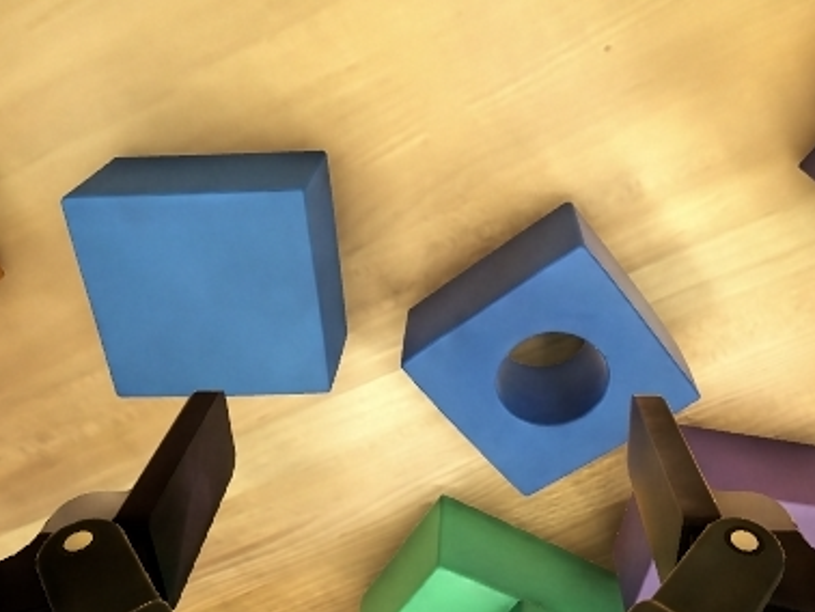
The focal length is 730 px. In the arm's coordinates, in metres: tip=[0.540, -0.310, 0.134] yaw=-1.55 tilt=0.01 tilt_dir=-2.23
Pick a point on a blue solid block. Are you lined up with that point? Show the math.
Blue solid block: pixel (201, 235)
Where the gripper would land: (447, 214)
Gap right in the picture ≈ -0.075 m
Gap up in the picture ≈ 0.010 m (measured parallel to the ground, though from here the point appears below the landing spot)
Picture right, in the arm's axes = (cos(yaw), sin(yaw)) = (cos(-1.55), sin(-1.55)) = (0.021, -1.000)
Picture up, in the arm's axes = (-sin(yaw), cos(yaw)) = (1.000, 0.021)
Move = gap right · picture right + gap up · picture up = -0.075 · (0.021, -1.000) + 0.010 · (1.000, 0.021) = (0.008, 0.075) m
New position = tip + move = (0.540, -0.310) + (0.008, 0.075) = (0.548, -0.235) m
Length of the move = √(0.008² + 0.075²) = 0.075 m
Lined up (within 0.02 m)? 0.075 ≥ 0.02, so no
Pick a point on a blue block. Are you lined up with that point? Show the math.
Blue block: pixel (548, 427)
Where the gripper would land: (447, 214)
Gap right in the picture ≈ 0.035 m
Gap up in the picture ≈ -0.066 m
Picture right, in the arm's axes = (cos(yaw), sin(yaw)) = (cos(-1.55), sin(-1.55)) = (0.021, -1.000)
Picture up, in the arm's axes = (-sin(yaw), cos(yaw)) = (1.000, 0.021)
Move = gap right · picture right + gap up · picture up = 0.035 · (0.021, -1.000) + (-0.066) · (1.000, 0.021) = (-0.065, -0.036) m
New position = tip + move = (0.540, -0.310) + (-0.065, -0.036) = (0.475, -0.346) m
Length of the move = √((-0.065)² + (-0.036)²) = 0.074 m
Lined up (within 0.02 m)? 0.074 ≥ 0.02, so no
